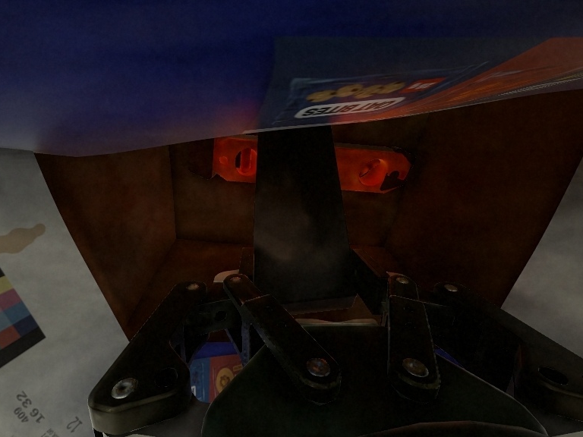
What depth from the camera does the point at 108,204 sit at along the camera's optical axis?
149mm

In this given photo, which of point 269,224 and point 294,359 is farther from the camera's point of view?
point 269,224

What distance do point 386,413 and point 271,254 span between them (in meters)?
0.11

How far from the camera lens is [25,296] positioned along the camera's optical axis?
0.07m

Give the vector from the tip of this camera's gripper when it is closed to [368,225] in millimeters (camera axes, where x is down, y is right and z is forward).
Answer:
(-18, 76, 124)

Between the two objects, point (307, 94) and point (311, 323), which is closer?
point (307, 94)

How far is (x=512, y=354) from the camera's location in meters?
0.10

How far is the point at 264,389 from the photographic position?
6.8cm

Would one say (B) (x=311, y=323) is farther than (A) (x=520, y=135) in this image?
No

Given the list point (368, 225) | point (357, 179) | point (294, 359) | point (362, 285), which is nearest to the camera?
point (294, 359)

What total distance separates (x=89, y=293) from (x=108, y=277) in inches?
2.58

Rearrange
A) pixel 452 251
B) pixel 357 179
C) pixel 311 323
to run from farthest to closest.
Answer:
pixel 357 179 > pixel 452 251 > pixel 311 323

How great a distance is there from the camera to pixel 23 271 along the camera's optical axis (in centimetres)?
7.5

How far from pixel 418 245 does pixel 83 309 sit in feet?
0.81

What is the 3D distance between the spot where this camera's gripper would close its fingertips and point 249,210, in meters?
0.12

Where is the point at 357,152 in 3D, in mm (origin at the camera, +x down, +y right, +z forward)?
(-58, 55, 238)

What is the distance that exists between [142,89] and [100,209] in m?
0.14

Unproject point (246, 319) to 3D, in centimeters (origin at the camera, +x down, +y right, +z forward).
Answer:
(3.7, -1.7, 9.3)

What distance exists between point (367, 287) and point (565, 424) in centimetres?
7.6

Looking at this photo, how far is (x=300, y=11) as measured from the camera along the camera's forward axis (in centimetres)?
2.8

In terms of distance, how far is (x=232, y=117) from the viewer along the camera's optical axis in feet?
0.19

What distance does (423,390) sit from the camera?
0.07 meters

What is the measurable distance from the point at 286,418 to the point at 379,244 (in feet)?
0.87

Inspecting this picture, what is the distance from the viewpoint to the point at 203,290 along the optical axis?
0.10 meters

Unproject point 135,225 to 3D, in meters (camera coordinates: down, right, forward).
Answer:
(0.005, -0.117, 0.181)

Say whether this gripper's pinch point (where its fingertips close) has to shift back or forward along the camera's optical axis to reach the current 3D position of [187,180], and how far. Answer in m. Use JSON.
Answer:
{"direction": "forward", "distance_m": 0.080}

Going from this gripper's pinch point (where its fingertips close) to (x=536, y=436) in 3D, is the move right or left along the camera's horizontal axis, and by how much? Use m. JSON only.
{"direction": "right", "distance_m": 0.029}
